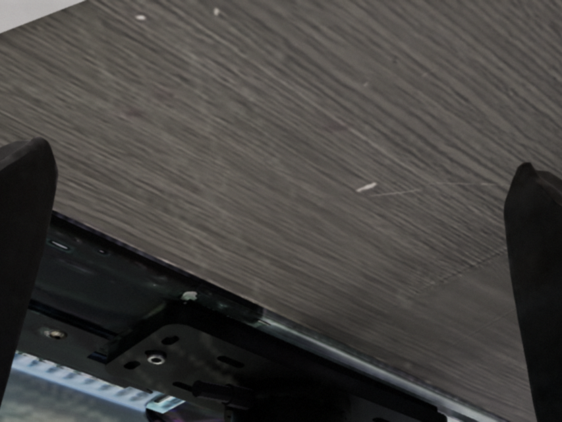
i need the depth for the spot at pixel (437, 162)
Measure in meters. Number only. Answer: 0.296
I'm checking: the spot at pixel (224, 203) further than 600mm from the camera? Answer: No
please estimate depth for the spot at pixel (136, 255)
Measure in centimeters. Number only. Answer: 34.6
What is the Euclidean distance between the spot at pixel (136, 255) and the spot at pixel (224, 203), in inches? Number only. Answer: 2.1
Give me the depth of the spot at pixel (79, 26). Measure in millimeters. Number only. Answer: 248
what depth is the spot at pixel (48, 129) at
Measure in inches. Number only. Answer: 11.2
